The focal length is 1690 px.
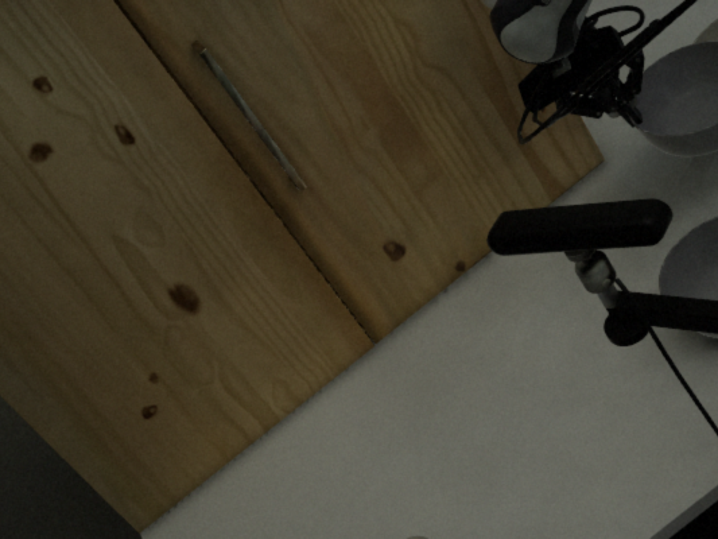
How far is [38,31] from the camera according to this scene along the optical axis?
1869 millimetres

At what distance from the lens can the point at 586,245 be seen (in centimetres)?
150.1

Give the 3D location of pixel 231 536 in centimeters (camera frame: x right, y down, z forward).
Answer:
(-16.3, 34.1, 215.7)

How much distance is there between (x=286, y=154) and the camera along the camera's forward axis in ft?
6.809

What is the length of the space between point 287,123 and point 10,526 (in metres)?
0.941

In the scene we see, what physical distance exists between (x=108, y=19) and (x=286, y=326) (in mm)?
496

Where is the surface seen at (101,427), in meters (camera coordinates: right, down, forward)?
(-0.325, 0.200, 2.141)

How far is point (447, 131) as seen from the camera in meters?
2.162

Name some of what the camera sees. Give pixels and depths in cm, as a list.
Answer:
- grey bowl [679,107]: 216.4 cm

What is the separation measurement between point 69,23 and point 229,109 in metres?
0.230

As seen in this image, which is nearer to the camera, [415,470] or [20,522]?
[415,470]

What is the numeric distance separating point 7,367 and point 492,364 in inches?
23.62

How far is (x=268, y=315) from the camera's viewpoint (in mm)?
2171

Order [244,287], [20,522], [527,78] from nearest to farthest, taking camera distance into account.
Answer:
[527,78] → [244,287] → [20,522]

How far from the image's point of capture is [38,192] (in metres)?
1.956

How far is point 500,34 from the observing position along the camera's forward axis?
1.855m

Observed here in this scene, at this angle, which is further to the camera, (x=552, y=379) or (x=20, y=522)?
(x=20, y=522)

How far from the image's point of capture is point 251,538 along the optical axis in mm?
2138
